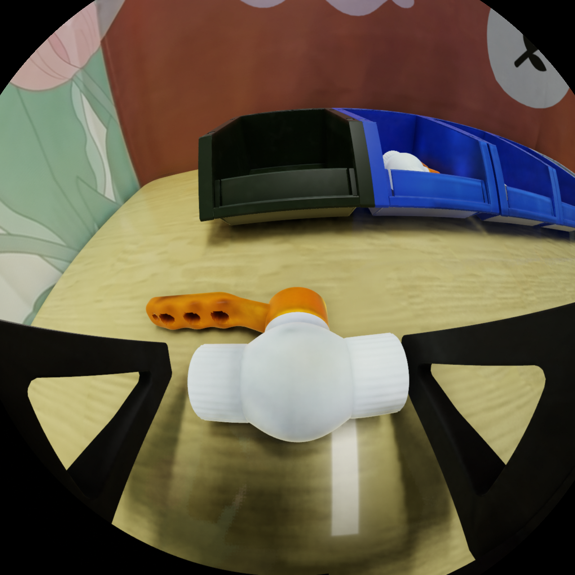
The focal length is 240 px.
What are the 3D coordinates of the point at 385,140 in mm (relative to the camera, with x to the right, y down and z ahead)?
(126, -190, 250)

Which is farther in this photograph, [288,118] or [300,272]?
[288,118]

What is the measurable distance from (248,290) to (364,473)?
4.47 inches

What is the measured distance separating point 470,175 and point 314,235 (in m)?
0.16

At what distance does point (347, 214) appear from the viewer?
18.4 centimetres

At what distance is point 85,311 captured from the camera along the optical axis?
0.14 m

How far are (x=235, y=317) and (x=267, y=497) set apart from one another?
0.269 ft

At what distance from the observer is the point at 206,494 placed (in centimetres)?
6.6

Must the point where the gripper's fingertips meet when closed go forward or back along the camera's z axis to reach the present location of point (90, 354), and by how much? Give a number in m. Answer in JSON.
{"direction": "back", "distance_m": 0.041}

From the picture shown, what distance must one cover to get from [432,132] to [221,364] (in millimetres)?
303

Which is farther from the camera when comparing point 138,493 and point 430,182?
point 430,182

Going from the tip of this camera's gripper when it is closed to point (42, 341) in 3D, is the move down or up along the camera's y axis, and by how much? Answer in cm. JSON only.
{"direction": "up", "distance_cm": 1.6}

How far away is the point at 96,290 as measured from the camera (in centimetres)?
15.8

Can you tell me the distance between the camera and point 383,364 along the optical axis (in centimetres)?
6.5

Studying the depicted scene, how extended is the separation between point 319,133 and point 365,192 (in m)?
0.16

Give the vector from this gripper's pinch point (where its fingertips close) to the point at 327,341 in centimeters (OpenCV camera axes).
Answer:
(1.3, -1.1, -1.4)

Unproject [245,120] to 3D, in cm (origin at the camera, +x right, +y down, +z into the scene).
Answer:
(-5.0, -20.2, 23.6)

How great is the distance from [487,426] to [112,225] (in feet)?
1.27

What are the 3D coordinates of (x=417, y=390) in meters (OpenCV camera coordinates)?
(0.043, 0.034, 0.066)

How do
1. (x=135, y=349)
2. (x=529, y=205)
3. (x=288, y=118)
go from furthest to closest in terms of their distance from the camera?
(x=288, y=118)
(x=529, y=205)
(x=135, y=349)

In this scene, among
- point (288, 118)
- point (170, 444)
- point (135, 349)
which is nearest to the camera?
point (135, 349)

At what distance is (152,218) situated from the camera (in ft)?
0.76

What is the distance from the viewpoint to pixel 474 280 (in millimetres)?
128

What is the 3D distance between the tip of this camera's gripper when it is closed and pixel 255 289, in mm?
66

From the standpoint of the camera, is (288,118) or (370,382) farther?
(288,118)

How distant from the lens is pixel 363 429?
0.08 m

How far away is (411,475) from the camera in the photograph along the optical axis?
64 millimetres
